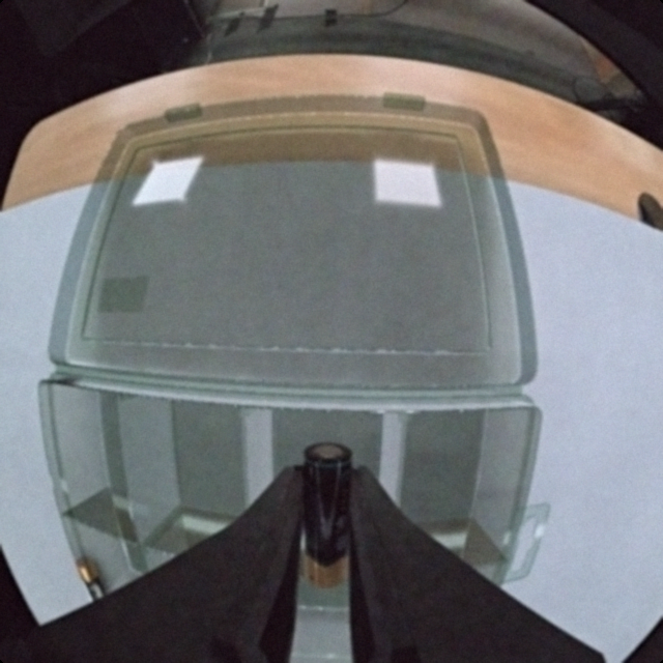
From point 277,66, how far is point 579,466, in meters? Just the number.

0.300

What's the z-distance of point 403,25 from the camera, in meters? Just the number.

0.828

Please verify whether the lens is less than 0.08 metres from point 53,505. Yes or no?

no

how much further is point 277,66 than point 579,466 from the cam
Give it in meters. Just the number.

0.029

